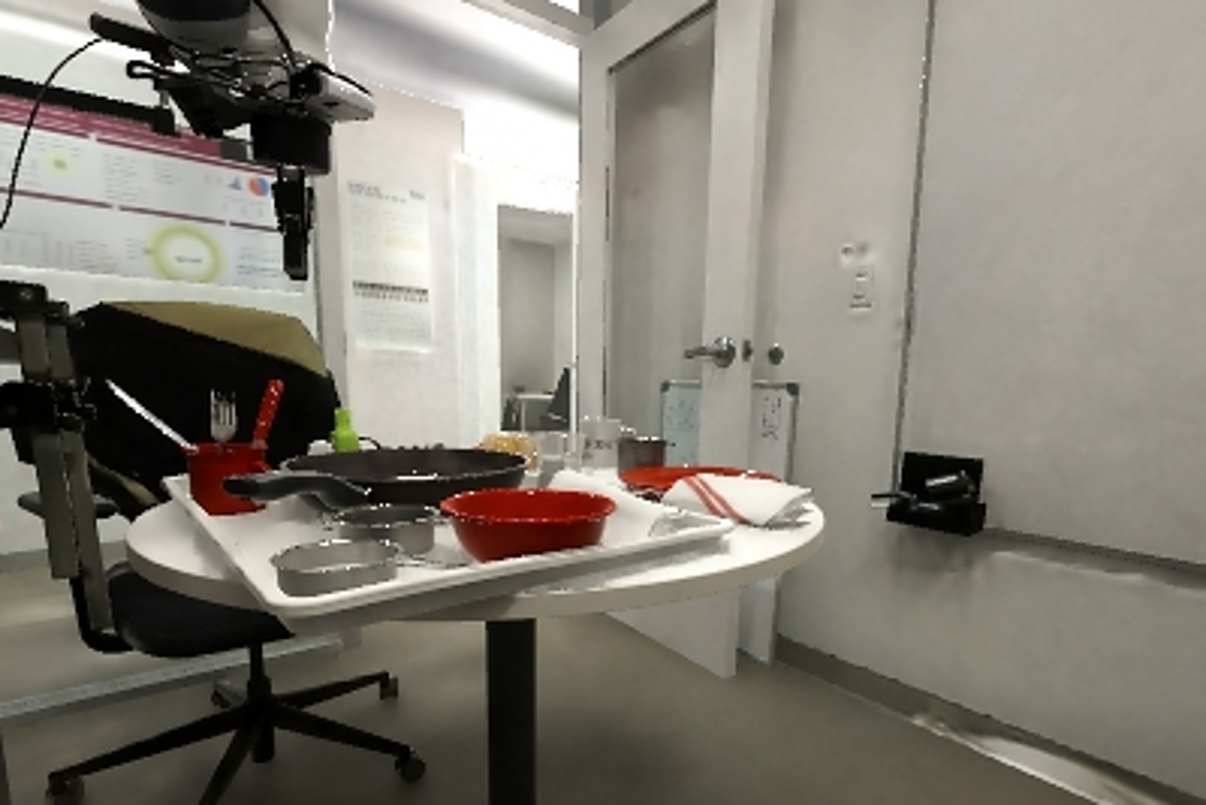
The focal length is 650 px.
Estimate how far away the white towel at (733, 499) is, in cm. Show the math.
Physical span ≈ 18.4 cm
Opposite edges: (669, 490), (813, 511)
Span in pixels = sqrt((813 - 669)^2 + (511 - 490)^2) = 146 px
Distance = focal length * physical span / span in pixels = 650 * 18.4 / 146 = 81.9 cm
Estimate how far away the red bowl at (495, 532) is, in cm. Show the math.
Physical span ≈ 13.9 cm
Opposite edges: (455, 530), (614, 510)
Span in pixels = sqrt((614 - 455)^2 + (530 - 510)^2) = 160 px
Distance = focal length * physical span / span in pixels = 650 * 13.9 / 160 = 56.5 cm
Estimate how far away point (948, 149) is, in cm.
156.3
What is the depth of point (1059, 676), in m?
1.49
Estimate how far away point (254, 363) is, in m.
1.62
